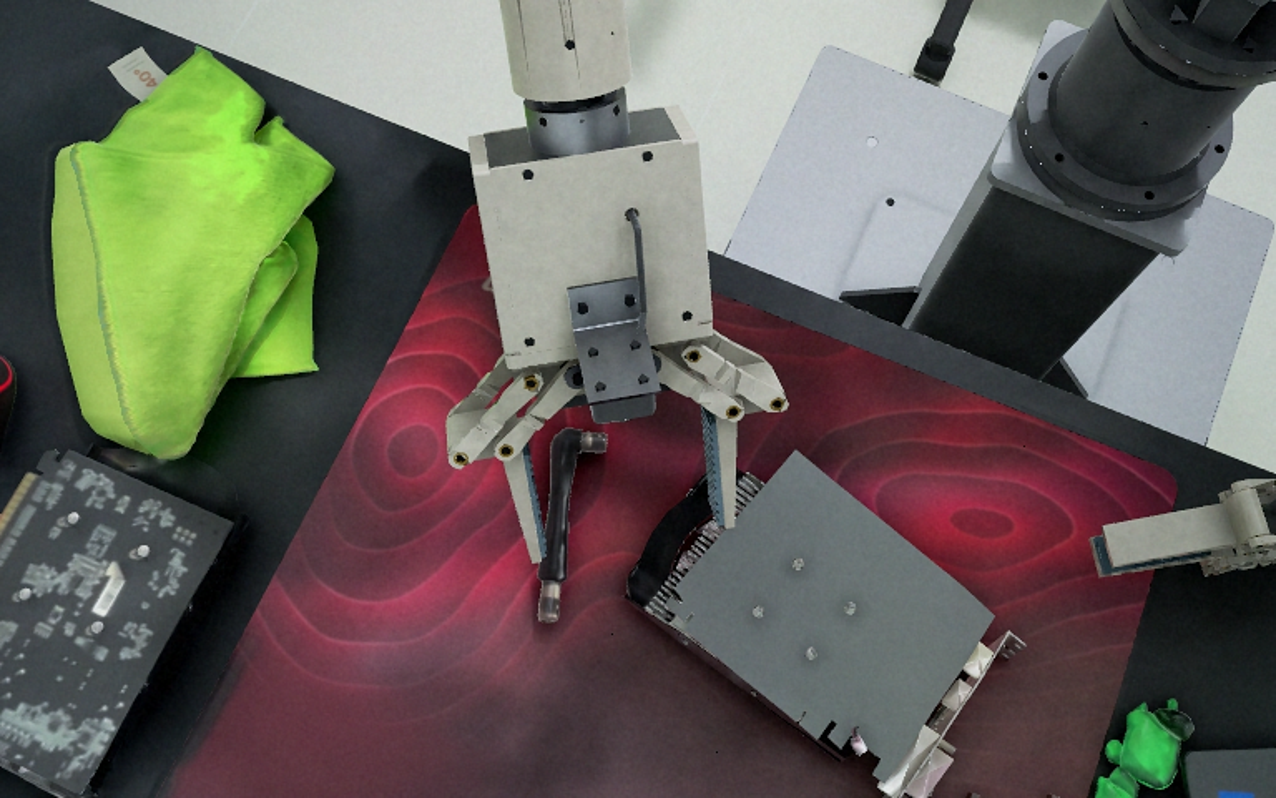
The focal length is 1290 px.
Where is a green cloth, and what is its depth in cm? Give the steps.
Position in the image: (215, 275)
Opposite edges: (51, 241), (315, 263)
Size in pixels = √((315 − 51)² + (263 − 241)²) = 265 px
Actual size ≈ 15.5 cm
Depth = focal length × actual size / size in pixels = 1290 × 15.5 / 265 = 75.5 cm
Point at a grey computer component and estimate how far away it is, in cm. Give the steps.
Position in the image: (848, 559)
Opposite edges: (784, 711), (919, 550)
Size in pixels = √((919 − 784)² + (711 − 550)²) = 210 px
Actual size ≈ 11.1 cm
Depth = focal length × actual size / size in pixels = 1290 × 11.1 / 210 = 68.2 cm
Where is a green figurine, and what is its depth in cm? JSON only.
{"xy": [1160, 753], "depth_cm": 66.4}
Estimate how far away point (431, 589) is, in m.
0.699
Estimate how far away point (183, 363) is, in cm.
70.0
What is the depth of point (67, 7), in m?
0.815
